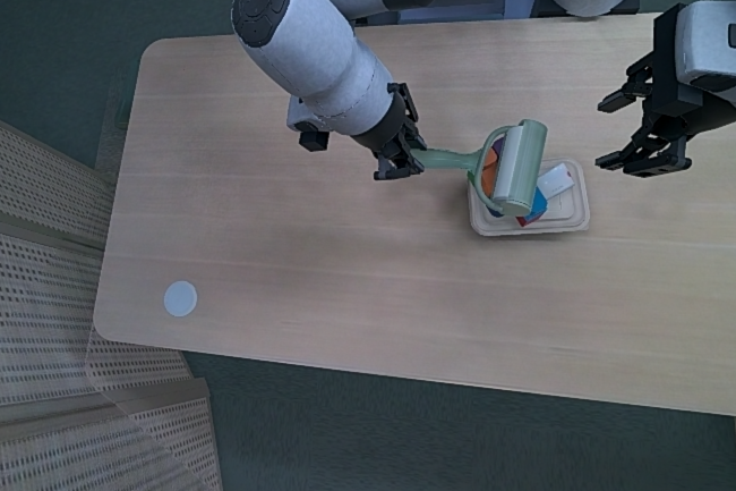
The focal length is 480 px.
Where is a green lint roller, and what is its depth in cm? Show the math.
Location: (523, 163)
Opposite edges: (426, 148), (538, 171)
Apparent span = sqrt((538 - 426)**2 + (171 - 148)**2) = 114 px
Physical span ~ 15.0 cm
Depth = focal length * physical span / apparent span = 480 * 15.0 / 114 = 63.2 cm
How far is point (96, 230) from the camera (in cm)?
154.8
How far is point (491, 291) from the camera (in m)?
0.832
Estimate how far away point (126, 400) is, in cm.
122.1
